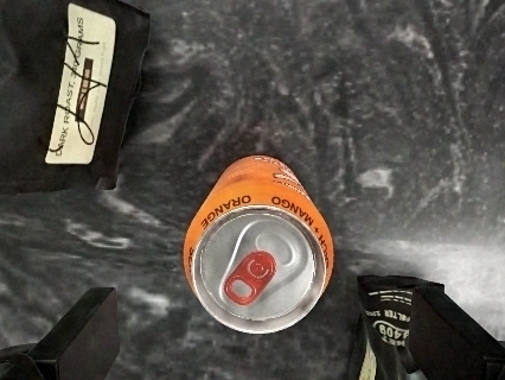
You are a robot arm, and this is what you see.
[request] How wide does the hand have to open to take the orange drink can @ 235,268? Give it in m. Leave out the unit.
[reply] 0.061
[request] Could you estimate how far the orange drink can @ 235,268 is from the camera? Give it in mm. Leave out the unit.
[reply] 166
